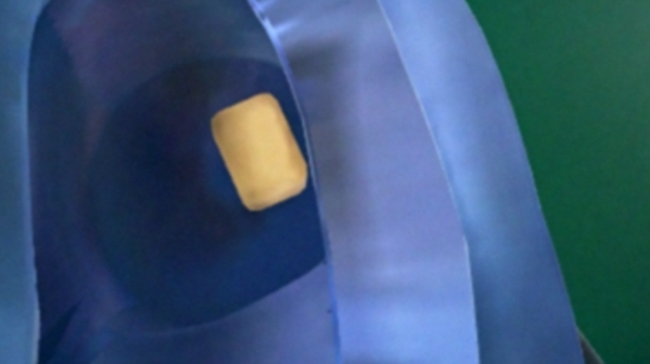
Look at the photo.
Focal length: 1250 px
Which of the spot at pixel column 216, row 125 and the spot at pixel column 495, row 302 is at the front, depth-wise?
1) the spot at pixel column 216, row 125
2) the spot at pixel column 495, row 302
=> 2)
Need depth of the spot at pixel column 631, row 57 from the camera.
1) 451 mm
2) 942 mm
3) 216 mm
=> 1)
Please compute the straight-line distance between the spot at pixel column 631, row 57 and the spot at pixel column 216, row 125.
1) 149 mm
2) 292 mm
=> 2)
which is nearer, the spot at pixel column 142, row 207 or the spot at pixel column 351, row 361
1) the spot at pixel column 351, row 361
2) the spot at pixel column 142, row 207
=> 1)
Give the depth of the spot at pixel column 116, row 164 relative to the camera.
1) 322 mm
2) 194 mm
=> 2)
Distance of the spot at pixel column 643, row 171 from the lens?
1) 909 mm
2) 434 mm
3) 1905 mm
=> 2)
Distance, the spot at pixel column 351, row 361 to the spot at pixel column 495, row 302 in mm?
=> 12 mm
